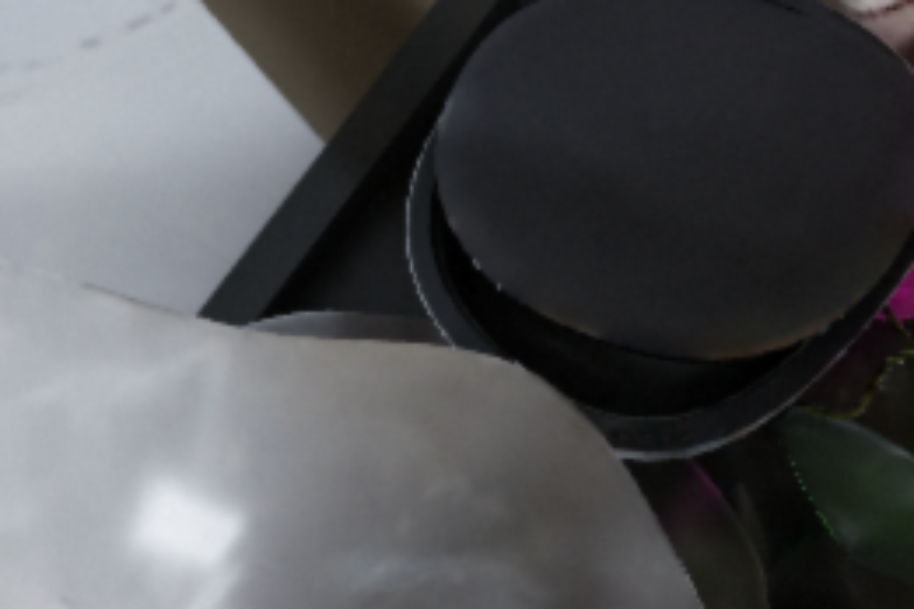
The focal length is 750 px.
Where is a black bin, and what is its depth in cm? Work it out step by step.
Position in the image: (576, 218)
Edges: (469, 59), (868, 325)
Size in pixels = √((868 - 469)² + (325 - 59)²) = 480 px
True size ≈ 16.8 cm
Depth = focal length · true size / size in pixels = 750 · 16.8 / 480 = 26.2 cm
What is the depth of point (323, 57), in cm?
105.4
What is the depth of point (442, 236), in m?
0.279
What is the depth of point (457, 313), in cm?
26.3
